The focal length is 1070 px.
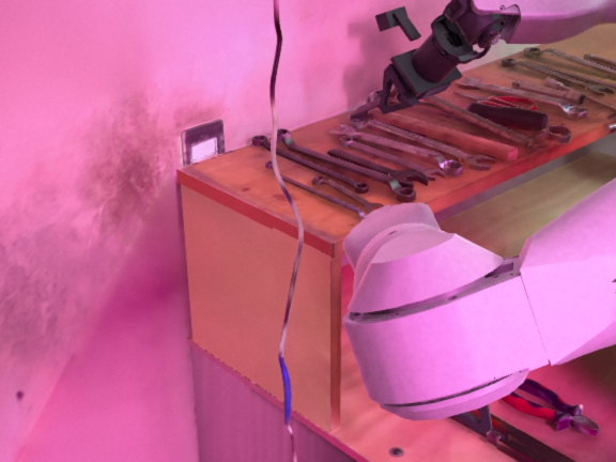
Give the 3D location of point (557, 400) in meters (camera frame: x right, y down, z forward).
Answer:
(0.331, 0.225, 1.424)

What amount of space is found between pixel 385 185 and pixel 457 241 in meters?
0.728

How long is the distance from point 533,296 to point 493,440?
2.442 ft

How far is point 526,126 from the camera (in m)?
1.556

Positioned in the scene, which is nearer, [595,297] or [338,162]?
[595,297]

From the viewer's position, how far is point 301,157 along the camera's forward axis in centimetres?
149.9

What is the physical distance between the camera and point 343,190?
1.375 metres

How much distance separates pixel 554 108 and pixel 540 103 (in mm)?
30

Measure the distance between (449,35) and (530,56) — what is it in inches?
17.04

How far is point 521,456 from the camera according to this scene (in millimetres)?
1328

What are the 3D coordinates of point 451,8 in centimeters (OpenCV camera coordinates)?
(19.2, -29.8, 142.8)

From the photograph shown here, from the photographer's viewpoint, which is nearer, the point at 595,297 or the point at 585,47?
the point at 595,297

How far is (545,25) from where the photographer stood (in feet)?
4.627

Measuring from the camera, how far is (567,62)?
1853 millimetres

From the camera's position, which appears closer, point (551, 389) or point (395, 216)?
point (395, 216)

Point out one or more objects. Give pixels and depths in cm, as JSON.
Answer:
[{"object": "spanner", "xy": [357, 188], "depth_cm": 138.6}]

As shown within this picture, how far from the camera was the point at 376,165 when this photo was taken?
145.6 cm

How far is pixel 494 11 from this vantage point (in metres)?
1.391
